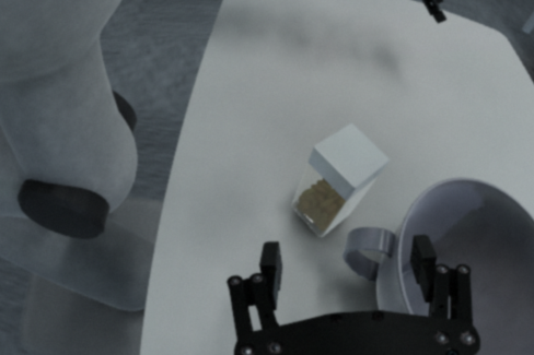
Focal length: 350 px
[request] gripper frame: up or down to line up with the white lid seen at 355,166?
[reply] Down.
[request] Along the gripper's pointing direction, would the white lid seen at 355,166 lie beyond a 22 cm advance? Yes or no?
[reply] No.
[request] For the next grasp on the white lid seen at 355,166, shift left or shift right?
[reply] Right.
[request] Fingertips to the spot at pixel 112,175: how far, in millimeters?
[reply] 258 mm.
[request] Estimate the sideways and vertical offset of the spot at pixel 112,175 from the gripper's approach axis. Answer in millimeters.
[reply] Left 217 mm, down 29 mm.
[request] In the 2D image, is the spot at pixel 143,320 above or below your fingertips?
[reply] Below.
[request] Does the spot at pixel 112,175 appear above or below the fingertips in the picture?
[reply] Above.
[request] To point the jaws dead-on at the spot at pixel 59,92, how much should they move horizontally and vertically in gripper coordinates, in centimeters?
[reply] Left 20.1 cm, up 7.4 cm.
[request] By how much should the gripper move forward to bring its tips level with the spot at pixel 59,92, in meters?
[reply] 0.069 m.
